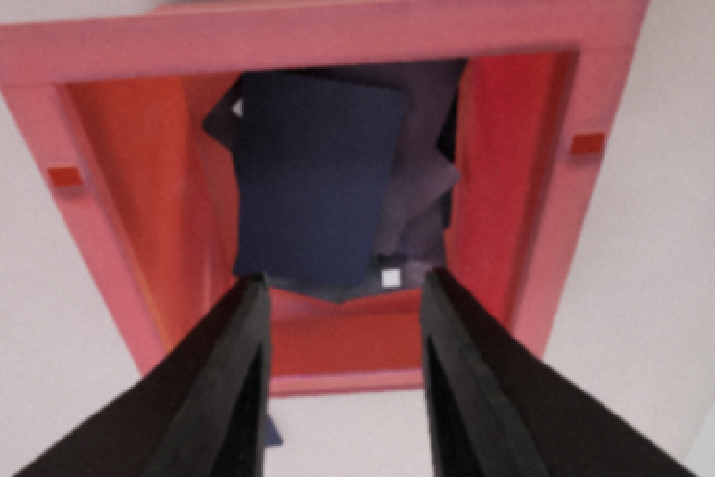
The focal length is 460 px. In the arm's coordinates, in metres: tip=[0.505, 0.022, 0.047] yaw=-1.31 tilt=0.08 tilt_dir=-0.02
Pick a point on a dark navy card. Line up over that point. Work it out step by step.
Dark navy card: at (310, 149)
Spot straight below the gripper: (338, 144)
Gap right in the image ≈ -0.010 m
Gap up in the image ≈ -0.002 m
Image right, in the arm's axes = (cos(yaw), sin(yaw)) = (cos(-1.31), sin(-1.31)) = (0.258, -0.966)
Image up, in the arm's axes = (-sin(yaw), cos(yaw)) = (0.966, 0.258)
Move = gap right × image right + gap up × image up = -0.010 × (0.258, -0.966) + (-0.002) × (0.966, 0.258) = (-0.005, 0.009) m
Target = tip + move = (0.505, 0.022) + (-0.005, 0.009) = (0.500, 0.031) m
Distance to move = √((-0.005)² + 0.009²) = 0.010 m
Lined up to begin with (within 0.02 m)? 0.010 < 0.02, so yes
